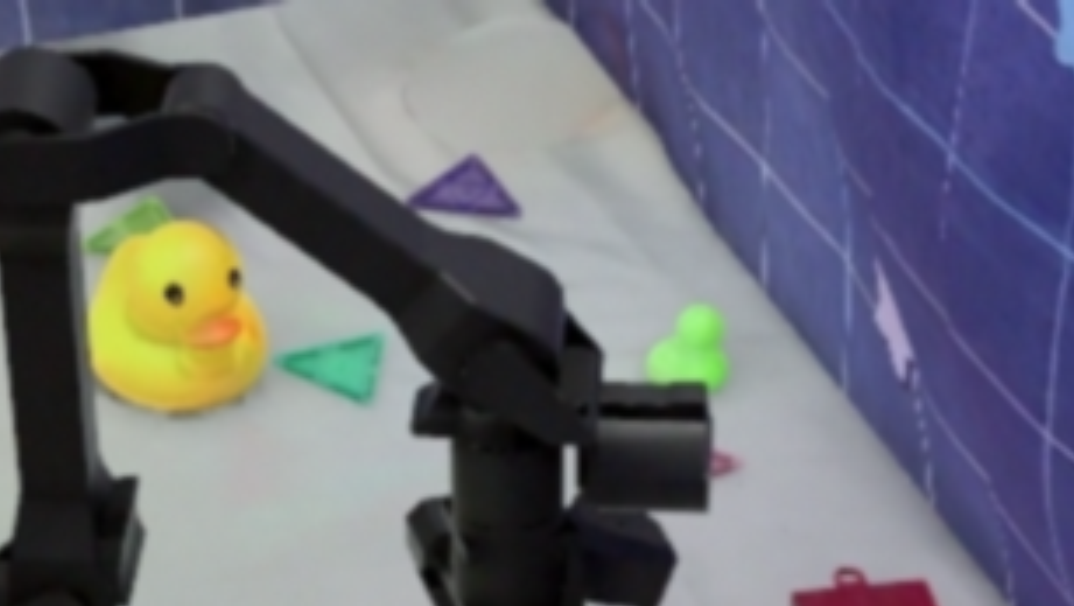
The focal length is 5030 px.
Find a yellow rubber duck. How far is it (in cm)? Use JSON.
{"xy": [180, 348], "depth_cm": 288.3}
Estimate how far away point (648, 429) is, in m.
2.481
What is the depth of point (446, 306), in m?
2.428
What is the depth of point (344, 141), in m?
3.142
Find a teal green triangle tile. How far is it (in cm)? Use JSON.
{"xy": [344, 366], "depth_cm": 293.7}
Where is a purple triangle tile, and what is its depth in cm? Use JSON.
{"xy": [474, 183], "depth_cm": 310.1}
